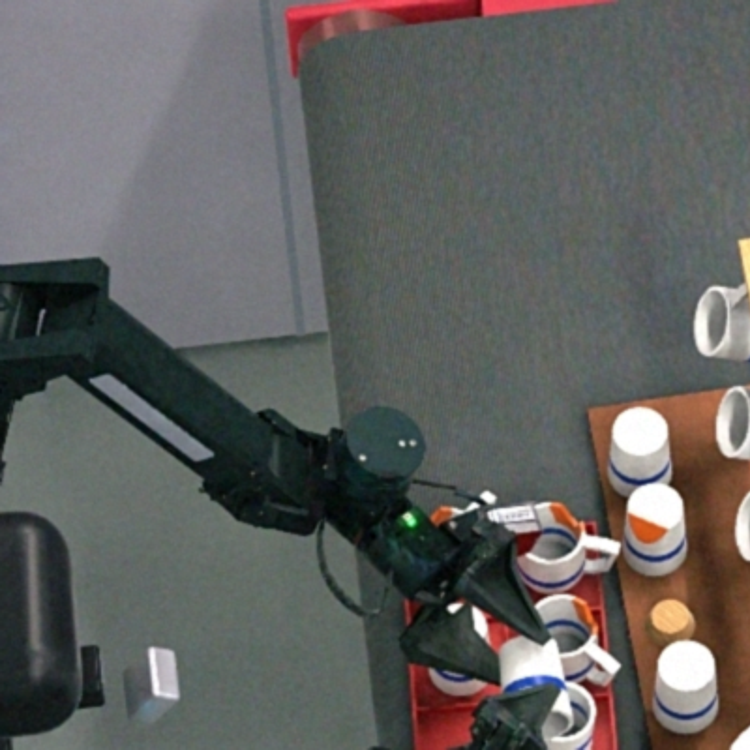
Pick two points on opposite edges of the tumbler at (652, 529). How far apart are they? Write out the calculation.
True span ≈ 4.8 cm
Edges: (624, 529), (684, 529)
Span in pixels = 684 - 624 = 60 px
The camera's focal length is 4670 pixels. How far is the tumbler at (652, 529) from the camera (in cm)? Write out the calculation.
Depth = focal length × true span / span in pixels = 4670 × 4.8 / 60 = 373.6 cm
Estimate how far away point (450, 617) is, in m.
3.57
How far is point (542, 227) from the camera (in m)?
3.95
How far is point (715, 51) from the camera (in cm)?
404.5
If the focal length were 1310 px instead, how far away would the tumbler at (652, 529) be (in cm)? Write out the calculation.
Depth = focal length × true span / span in pixels = 1310 × 4.8 / 60 = 104.8 cm
